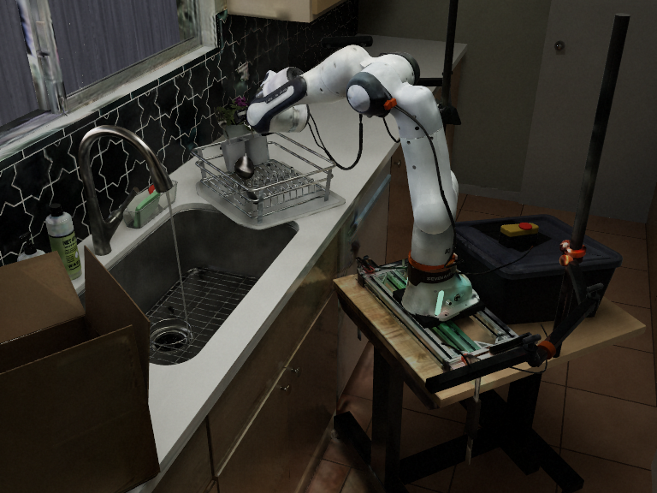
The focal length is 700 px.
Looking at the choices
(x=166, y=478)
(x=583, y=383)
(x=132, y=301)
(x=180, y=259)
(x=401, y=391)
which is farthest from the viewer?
(x=583, y=383)

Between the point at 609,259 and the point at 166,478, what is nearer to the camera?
the point at 166,478

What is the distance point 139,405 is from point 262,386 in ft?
2.078

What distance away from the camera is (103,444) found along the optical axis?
1.164 metres

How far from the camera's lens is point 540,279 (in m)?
1.895

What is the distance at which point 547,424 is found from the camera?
8.642 ft

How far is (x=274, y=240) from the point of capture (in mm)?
2166

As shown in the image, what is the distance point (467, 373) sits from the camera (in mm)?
1288

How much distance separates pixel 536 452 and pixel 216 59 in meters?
1.737

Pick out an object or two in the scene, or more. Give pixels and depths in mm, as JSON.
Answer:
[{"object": "sink bottom grid", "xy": [200, 269], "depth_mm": 2279}, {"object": "faucet spout", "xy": [161, 185], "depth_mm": 1728}, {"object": "spoon", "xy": [244, 167], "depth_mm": 2299}, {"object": "cabinet door", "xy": [304, 427], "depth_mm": 2203}, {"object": "silver dish rack", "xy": [261, 191], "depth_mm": 2007}]

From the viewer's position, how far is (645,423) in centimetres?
264.6

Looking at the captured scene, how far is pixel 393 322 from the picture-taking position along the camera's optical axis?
2008 mm

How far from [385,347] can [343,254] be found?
1.405 feet

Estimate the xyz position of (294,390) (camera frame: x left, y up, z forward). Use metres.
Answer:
(0.098, -0.418, 2.034)

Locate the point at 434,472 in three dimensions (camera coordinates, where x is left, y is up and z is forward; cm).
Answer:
(-34.9, -74.8, 231.8)

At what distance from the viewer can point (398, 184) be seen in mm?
2920

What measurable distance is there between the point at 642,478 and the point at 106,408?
1997 mm

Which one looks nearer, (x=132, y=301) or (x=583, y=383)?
(x=132, y=301)
